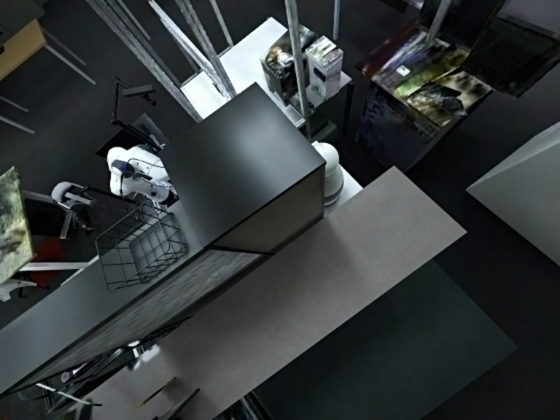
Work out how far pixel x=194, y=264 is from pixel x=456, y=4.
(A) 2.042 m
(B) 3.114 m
(A) 2.042 m
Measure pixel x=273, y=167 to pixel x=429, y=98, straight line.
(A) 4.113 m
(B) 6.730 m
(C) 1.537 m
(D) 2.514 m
(C) 1.537 m
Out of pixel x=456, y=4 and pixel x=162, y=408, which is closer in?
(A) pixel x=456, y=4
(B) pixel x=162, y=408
(B) pixel x=162, y=408
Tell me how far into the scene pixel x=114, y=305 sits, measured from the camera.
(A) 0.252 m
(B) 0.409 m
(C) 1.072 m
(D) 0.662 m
(B) 0.409 m
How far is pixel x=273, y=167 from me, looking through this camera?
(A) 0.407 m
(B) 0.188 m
(A) 0.407 m
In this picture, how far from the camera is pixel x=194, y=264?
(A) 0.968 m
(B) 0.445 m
(B) 0.445 m
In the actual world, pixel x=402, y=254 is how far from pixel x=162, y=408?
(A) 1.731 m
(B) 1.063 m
(B) 1.063 m
